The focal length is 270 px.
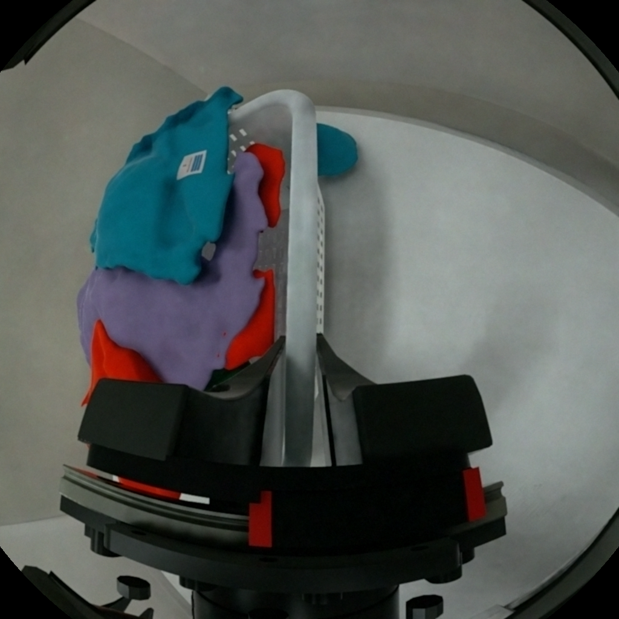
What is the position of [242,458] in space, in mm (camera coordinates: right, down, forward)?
(-17, 38, 60)

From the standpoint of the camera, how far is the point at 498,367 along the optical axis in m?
0.15

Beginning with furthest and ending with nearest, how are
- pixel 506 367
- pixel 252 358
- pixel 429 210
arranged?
pixel 252 358, pixel 429 210, pixel 506 367

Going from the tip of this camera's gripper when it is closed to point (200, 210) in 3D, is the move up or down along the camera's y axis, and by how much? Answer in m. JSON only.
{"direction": "up", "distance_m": 0.066}

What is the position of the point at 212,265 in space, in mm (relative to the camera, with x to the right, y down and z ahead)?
(-60, -28, 158)

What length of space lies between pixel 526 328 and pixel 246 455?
0.19 metres

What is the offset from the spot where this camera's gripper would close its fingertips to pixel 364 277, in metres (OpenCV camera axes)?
(0.048, -0.037, 0.063)

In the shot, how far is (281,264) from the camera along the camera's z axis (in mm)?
247

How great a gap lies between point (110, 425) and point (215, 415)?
0.02 meters

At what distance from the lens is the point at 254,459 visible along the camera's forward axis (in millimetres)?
71

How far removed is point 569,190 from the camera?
12.2 cm

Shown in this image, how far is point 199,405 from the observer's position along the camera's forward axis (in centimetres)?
3.9

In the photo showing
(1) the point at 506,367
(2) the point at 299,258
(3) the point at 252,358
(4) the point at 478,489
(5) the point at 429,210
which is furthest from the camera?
(3) the point at 252,358

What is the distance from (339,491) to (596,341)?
21.7 cm

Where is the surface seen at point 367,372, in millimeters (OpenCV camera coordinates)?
(45, 49, 202)

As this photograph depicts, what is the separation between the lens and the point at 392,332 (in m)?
0.20

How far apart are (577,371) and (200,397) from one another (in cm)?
22.4

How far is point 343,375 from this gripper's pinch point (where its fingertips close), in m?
0.06

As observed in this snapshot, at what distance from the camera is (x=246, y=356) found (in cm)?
14.0

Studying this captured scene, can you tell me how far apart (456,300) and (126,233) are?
23.3 cm

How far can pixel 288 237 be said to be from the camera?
0.24 m

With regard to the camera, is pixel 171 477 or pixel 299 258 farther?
pixel 299 258

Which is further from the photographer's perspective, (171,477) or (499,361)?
(499,361)

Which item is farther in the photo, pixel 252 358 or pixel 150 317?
pixel 252 358

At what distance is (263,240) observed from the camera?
259mm

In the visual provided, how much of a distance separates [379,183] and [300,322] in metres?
0.16

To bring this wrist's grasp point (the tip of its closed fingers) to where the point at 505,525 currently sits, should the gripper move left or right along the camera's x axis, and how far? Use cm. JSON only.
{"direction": "right", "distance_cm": 3.6}
